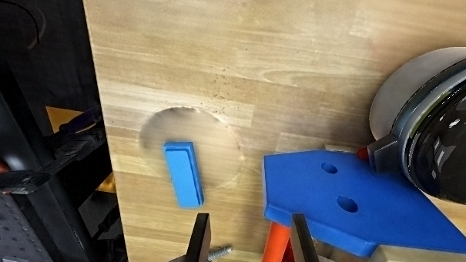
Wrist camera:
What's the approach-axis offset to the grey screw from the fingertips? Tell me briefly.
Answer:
Estimated 120 mm.
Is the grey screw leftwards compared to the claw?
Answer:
yes
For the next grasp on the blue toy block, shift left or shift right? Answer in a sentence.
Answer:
It's left for the blue toy block.
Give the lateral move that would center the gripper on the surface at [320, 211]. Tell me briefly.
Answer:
51 mm right or so.
